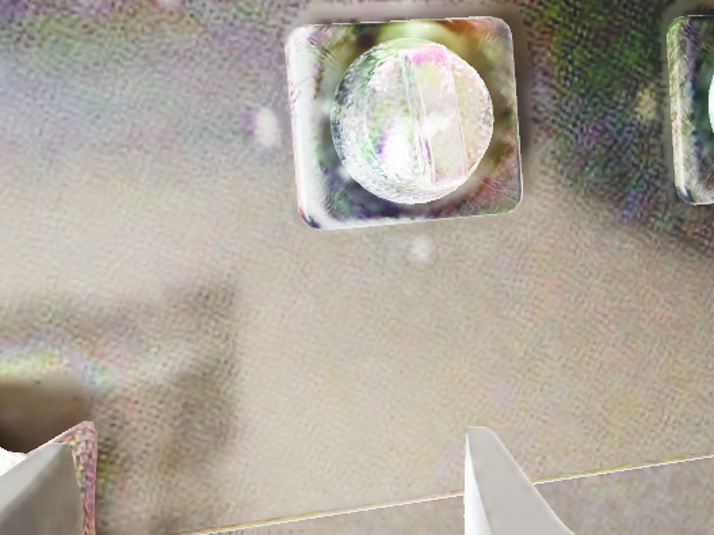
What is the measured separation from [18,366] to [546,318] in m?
0.12

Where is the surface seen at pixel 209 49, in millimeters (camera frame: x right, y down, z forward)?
(-33, -48, 273)

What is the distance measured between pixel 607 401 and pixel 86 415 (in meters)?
0.12

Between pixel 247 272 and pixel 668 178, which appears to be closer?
pixel 247 272

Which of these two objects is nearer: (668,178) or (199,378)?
(199,378)

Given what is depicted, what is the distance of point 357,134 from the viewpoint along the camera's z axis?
26.7cm

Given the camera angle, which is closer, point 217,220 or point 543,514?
point 543,514

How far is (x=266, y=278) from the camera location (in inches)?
11.00

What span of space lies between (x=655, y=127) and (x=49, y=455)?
0.627 feet

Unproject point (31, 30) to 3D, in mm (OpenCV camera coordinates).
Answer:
(-69, -51, 265)

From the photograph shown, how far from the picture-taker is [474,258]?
290 mm

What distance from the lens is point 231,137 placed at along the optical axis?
276 millimetres

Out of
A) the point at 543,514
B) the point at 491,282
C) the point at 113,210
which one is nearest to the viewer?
the point at 543,514

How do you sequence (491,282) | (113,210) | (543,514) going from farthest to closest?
(491,282)
(113,210)
(543,514)

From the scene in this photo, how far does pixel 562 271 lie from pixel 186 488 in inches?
4.01

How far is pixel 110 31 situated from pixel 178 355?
72mm

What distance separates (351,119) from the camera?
268 mm

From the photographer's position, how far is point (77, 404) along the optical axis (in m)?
0.27

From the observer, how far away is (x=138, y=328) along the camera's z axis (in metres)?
0.27

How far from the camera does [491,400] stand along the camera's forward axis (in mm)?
293

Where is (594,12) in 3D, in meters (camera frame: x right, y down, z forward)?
(0.057, -0.061, 0.293)

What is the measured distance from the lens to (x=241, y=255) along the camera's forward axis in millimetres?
278
